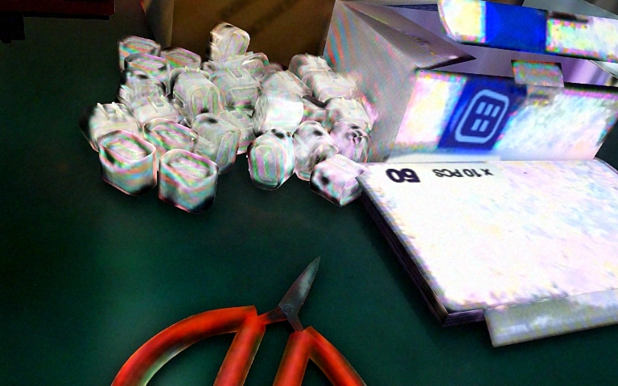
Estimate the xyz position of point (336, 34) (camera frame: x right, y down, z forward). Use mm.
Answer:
(20, -115, 360)

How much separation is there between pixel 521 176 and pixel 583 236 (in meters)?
0.058

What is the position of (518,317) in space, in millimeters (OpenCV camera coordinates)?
(98, 58, 232)

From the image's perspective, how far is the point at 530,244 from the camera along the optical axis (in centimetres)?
26.8

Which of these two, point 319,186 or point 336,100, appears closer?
point 319,186

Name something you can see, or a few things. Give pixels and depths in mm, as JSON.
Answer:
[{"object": "white plastic cap", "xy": [187, 173], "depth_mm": 250}, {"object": "orange-handled scissors", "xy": [229, 318], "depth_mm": 199}, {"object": "white connector shell", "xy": [126, 155], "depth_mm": 251}]

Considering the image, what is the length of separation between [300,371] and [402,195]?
126 millimetres

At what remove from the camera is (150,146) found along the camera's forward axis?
0.845 feet

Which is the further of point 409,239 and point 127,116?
point 127,116

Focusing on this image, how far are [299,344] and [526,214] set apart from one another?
17.0cm

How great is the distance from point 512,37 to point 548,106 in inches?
2.66

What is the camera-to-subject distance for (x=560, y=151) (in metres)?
0.354

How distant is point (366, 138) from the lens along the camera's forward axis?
31.3 centimetres

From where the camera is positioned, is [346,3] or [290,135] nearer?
[290,135]

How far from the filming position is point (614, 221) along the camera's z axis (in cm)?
30.7

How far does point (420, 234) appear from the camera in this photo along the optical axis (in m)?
0.253

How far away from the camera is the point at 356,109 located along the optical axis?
0.322 metres

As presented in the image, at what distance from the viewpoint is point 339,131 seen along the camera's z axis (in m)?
0.310
